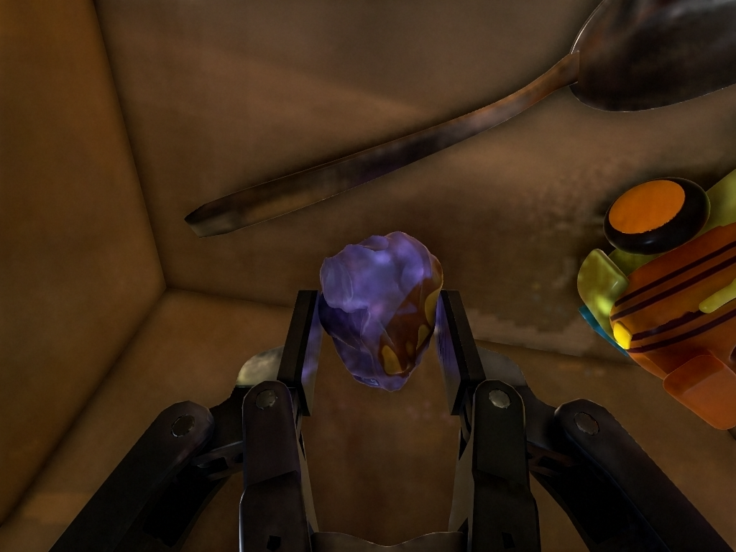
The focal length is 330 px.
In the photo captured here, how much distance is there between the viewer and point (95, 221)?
10.8cm

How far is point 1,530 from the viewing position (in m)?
0.092

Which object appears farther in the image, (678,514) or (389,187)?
(389,187)

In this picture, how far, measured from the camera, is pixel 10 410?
0.089m

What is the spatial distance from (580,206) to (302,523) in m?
0.140

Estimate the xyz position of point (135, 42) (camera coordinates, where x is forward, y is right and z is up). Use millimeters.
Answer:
(98, -70, 70)

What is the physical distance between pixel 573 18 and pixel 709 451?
0.213m

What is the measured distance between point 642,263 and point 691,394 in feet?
0.152

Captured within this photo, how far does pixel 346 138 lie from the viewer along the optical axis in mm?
115

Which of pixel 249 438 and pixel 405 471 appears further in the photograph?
pixel 405 471

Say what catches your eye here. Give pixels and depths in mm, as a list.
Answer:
- silver spoon (657,71): 94 mm

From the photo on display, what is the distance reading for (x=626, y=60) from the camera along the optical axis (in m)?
0.095

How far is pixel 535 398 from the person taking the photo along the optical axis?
88 millimetres

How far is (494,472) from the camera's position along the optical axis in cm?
6.9

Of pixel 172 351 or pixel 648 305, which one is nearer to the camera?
pixel 648 305

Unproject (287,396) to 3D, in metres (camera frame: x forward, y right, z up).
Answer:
(0.082, -0.021, -0.031)

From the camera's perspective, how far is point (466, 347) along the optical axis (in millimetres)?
97

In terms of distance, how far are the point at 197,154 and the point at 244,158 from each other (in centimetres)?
1.7
